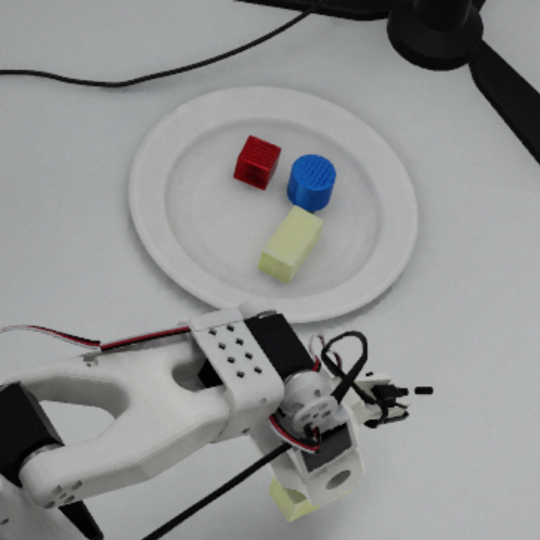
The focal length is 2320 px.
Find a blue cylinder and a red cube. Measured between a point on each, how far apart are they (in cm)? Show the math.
Blue cylinder: at (311, 195), depth ≈ 135.0 cm
Red cube: at (255, 162), depth ≈ 134.9 cm
Gap across the image ≈ 3.8 cm
Depth gap = 135.0 − 134.9 = 0.1 cm
Total distance = √(gap across the image² + depth gap²) = √(3.8² + 0.1²) = 3.8 cm
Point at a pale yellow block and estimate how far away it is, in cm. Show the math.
Pixel: (298, 231)
Edge pixels: (269, 275), (312, 214)
Apparent size = √((312 − 269)² + (275 − 214)²) = 75 px
Physical size ≈ 4.4 cm
Depth = focal length × physical size / apparent size = 2320 × 4.4 / 75 = 136.1 cm
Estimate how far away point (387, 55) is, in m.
1.445
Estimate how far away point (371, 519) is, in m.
1.260
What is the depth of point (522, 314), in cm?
135.6
